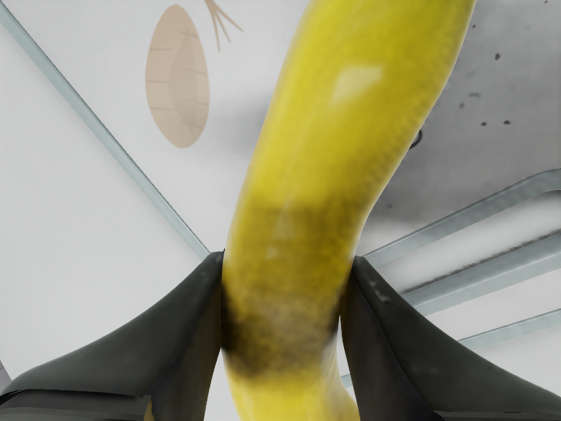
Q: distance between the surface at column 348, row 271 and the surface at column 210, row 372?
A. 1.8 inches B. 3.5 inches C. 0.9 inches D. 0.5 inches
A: A
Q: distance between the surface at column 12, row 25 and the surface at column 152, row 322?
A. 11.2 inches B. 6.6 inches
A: B
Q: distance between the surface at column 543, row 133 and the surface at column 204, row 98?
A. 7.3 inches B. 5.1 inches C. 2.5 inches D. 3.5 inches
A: B
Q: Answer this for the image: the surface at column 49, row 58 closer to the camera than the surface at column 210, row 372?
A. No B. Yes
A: A
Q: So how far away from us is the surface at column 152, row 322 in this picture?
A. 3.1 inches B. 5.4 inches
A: A
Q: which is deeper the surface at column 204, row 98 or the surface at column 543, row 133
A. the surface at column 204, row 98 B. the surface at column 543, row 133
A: A
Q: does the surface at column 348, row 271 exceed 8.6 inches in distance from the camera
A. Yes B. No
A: B
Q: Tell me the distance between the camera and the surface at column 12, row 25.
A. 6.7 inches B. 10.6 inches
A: A
